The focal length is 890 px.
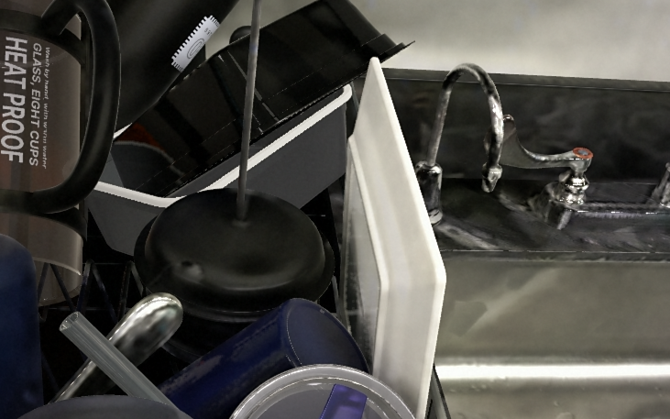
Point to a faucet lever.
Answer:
[529, 159]

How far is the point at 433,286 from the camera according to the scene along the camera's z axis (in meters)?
0.344

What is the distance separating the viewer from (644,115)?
0.852 m

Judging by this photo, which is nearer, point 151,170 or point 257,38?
point 257,38

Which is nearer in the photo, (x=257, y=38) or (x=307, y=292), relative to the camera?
(x=257, y=38)

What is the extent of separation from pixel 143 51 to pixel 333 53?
0.172 meters

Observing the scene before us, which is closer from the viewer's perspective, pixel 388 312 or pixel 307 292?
pixel 388 312

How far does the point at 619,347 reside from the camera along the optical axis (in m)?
0.867

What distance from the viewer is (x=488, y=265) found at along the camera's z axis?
787 mm

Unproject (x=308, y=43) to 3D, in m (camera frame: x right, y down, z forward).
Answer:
(-0.015, -0.091, 0.492)

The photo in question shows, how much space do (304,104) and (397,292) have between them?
136 millimetres

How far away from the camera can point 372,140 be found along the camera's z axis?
1.457 ft

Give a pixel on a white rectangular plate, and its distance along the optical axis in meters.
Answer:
(396, 252), 0.380 meters

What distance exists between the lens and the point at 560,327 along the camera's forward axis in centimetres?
84.2

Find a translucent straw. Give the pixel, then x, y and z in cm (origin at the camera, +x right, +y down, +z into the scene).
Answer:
(117,361), at (-8.1, 5.6, 33.1)

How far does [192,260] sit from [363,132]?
10.8 centimetres

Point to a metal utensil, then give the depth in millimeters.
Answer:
(153, 322), 339 millimeters

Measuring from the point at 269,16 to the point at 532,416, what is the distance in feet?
1.416

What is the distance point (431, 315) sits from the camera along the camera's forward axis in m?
0.352

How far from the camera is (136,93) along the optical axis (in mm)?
618

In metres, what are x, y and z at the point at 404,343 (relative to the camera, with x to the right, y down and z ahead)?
(0.030, 0.057, 0.379)
